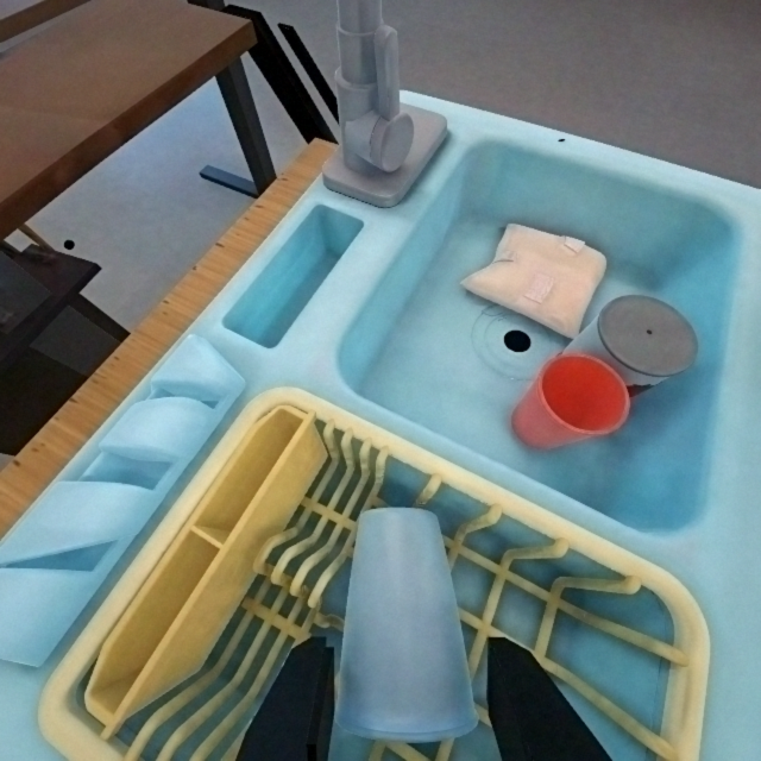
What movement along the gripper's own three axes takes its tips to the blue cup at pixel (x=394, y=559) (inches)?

left: 0.2, up: 1.1 and forward: 0.7

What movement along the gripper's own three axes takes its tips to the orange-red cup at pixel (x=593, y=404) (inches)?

right: 4.0, up: 3.2 and forward: 2.6

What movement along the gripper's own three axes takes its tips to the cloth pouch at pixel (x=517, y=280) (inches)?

right: 3.2, up: 6.2 and forward: 4.9

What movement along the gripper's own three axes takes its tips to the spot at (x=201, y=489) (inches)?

left: 3.1, up: 2.1 and forward: 0.8

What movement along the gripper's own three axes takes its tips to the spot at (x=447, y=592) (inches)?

right: 0.6, up: 0.6 and forward: 0.7

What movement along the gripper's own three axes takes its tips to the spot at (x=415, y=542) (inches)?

right: 0.1, up: 1.2 and forward: 0.9

